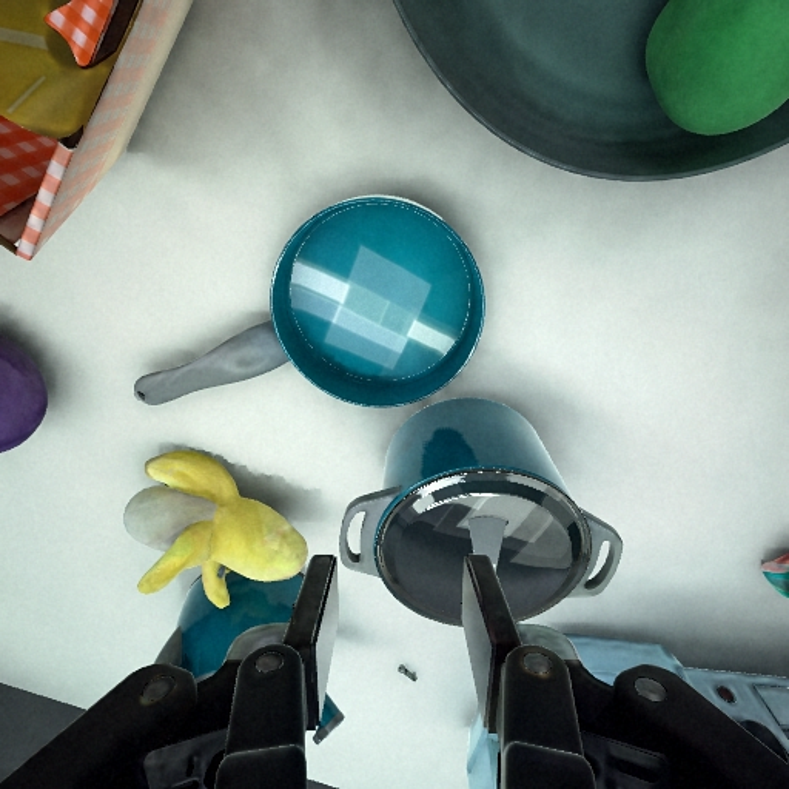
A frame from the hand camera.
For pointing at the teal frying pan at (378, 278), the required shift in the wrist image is up.
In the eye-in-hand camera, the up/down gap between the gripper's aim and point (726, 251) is 10.2 centimetres up.
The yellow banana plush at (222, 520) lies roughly 20.1 centimetres from the fingertips.
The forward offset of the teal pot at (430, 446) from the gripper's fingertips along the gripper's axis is 12.3 centimetres.
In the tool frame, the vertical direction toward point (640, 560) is down.
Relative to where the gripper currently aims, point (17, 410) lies 21.2 centimetres to the left and 1.6 centimetres up.
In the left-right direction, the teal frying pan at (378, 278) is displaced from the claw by 1.1 centimetres to the left.
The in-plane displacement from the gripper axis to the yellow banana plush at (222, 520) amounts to 11.1 centimetres to the left and 6.0 centimetres down.
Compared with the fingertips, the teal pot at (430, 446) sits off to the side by 1.8 centimetres to the right.
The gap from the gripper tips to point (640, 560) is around 30.3 centimetres.
